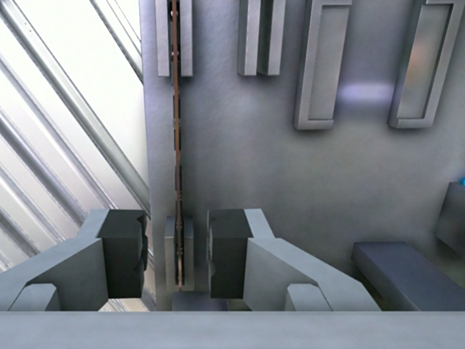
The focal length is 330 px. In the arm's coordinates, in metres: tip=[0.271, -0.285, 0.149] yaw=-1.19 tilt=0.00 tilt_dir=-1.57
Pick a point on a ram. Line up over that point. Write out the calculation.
Ram: pixel (179, 229)
Where the gripper would land: (180, 148)
Error right in the picture ≈ 0.000 m
Error up in the picture ≈ -0.030 m
Picture right, in the arm's axes = (cos(yaw), sin(yaw)) = (cos(-1.19), sin(-1.19)) = (0.372, -0.928)
Picture up, in the arm's axes = (-sin(yaw), cos(yaw)) = (0.928, 0.372)
Move = error right × picture right + error up × picture up = 0.000 × (0.372, -0.928) + (-0.030) × (0.928, 0.372) = (-0.028, -0.011) m
Target = tip + move = (0.271, -0.285) + (-0.028, -0.011) = (0.243, -0.296) m
Length of the move = √((-0.028)² + (-0.011)²) = 0.030 m
Lined up to begin with (within 0.02 m)? 0.030 ≥ 0.02, so no
